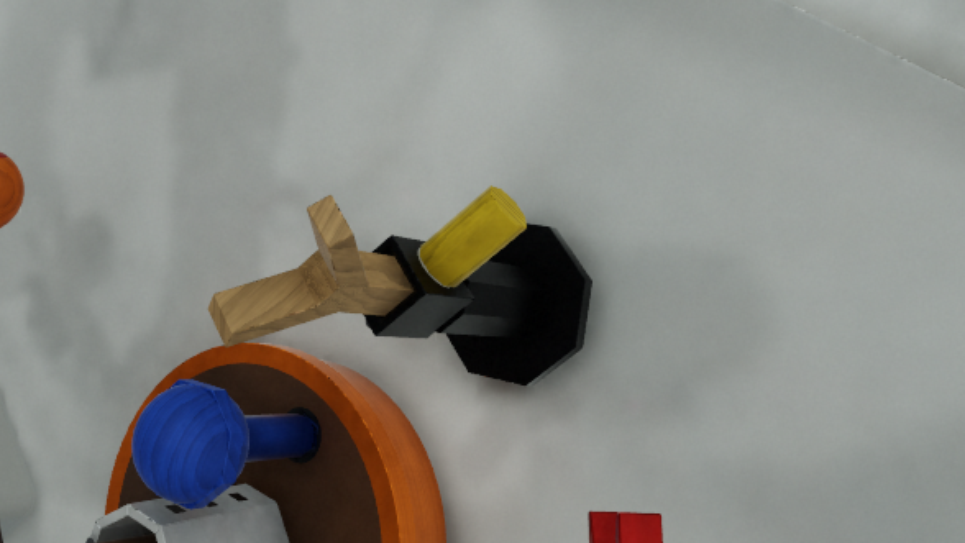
> What would you say the width of the yellow peg is? Tell me briefly.
1.5 cm wide.
> Estimate the distance that separates the yellow peg @ (504,220) and the blue bulb-headed stake @ (204,432). Tell me briefly.
About 10.3 cm.
> What would the yellow peg measure tip to tip? Tell me briefly.
About 3.0 cm.
